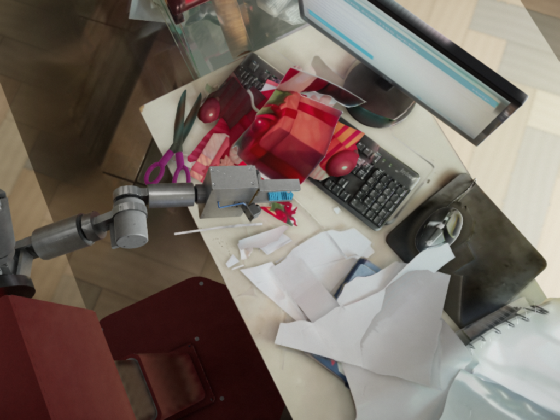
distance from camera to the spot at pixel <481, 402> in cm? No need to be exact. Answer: Seen from the camera, the spot at pixel <481, 402> lies at a depth of 108 cm.
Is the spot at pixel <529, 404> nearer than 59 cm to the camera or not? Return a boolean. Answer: False
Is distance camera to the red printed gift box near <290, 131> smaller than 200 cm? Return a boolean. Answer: True
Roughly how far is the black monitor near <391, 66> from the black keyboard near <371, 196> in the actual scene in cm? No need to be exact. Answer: As the crow flies, the black monitor near <391, 66> to the black keyboard near <371, 196> is 26 cm.
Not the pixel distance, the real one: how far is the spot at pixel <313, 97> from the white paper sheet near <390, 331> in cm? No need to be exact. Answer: The actual distance between the spot at pixel <313, 97> and the white paper sheet near <390, 331> is close to 50 cm.
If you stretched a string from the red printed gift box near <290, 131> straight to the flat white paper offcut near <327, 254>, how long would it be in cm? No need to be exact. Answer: Going straight from the red printed gift box near <290, 131> to the flat white paper offcut near <327, 254> covers 26 cm.
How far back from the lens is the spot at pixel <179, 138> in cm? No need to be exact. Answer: The spot at pixel <179, 138> has a depth from the camera of 124 cm.
